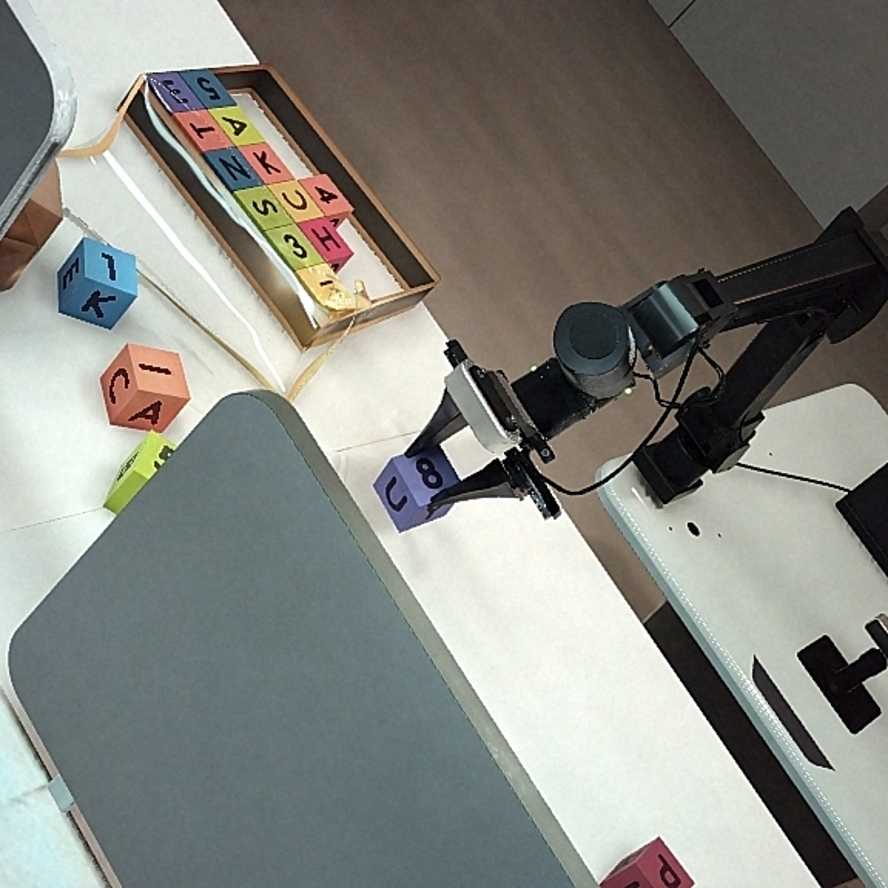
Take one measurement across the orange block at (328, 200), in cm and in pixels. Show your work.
Physical span ≈ 5.6 cm
Endpoints: (311, 177), (344, 220)
Span in pixels = sqrt((344 - 311)^2 + (220 - 177)^2) = 54 px
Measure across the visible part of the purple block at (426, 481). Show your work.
Physical span ≈ 6.9 cm
Endpoints: (384, 506), (452, 467)
Span in pixels = sqrt((452 - 384)^2 + (506 - 467)^2) = 78 px
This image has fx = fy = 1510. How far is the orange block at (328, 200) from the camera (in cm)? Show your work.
Distance = focal length * physical span / span in pixels = 1510 * 5.6 / 54 = 156.6 cm
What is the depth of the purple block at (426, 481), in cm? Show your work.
Distance = focal length * physical span / span in pixels = 1510 * 6.9 / 78 = 133.6 cm
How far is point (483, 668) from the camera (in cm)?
136.2
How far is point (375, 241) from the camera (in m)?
1.65
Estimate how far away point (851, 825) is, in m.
1.60
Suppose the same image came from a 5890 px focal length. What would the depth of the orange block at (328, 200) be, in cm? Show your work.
Distance = focal length * physical span / span in pixels = 5890 * 5.6 / 54 = 610.8 cm
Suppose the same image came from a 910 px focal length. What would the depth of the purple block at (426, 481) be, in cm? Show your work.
Distance = focal length * physical span / span in pixels = 910 * 6.9 / 78 = 80.5 cm
